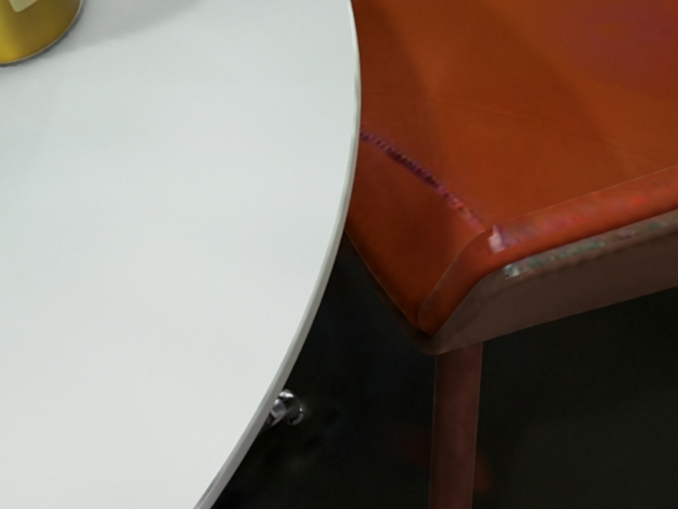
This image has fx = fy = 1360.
**Does the gap between the lens and the spot at (x=584, y=186) exceed 55cm? Answer yes or no.**
yes

**Does the gap between the lens and the spot at (x=328, y=55) exceed 150cm? Answer yes or no.**
no

**Does the gap between the lens and the spot at (x=12, y=459) exceed 40cm? Answer yes or no.**
yes

**Does the gap between the lens and the spot at (x=315, y=16) exceed 100cm? Answer yes or no.**
no

**Does the gap between the lens and the spot at (x=661, y=267) exceed 50cm? Answer yes or no.**
yes

**Does the gap between the lens and the spot at (x=38, y=156) exceed 200cm? Answer yes or no.**
no

